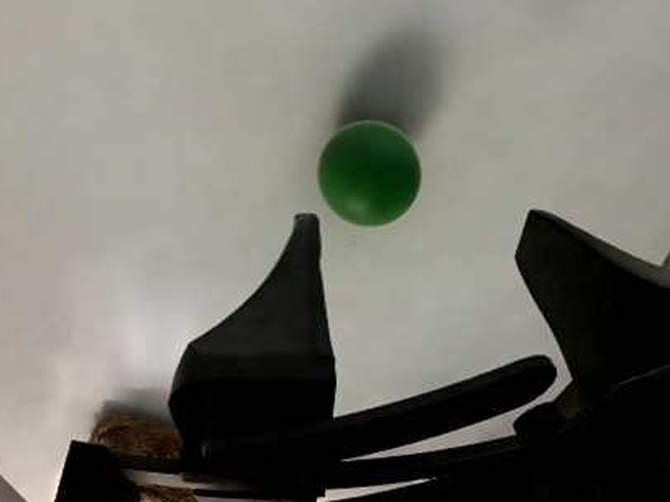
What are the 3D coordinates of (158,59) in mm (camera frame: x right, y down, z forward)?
(-76, -81, 148)

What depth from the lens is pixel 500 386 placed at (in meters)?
0.046

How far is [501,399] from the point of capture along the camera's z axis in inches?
1.90

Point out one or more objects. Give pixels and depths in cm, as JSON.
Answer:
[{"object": "green ball", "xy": [370, 182], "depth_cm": 14.6}]

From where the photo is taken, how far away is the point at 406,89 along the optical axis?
0.551 feet

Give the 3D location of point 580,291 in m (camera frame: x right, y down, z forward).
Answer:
(0.070, 0.013, 0.102)

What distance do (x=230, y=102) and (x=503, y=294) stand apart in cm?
20.3

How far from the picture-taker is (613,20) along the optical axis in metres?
0.150

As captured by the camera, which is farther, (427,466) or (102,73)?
(102,73)

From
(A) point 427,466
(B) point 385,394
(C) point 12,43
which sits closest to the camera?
(A) point 427,466

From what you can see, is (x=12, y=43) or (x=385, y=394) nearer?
(x=12, y=43)

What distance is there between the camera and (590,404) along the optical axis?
0.095 meters

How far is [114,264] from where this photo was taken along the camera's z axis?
0.211 metres

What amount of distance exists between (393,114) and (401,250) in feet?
0.255

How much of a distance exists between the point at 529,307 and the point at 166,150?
25.1cm

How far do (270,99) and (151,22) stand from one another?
2.47 inches

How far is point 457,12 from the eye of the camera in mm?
148

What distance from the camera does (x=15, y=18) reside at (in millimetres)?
123
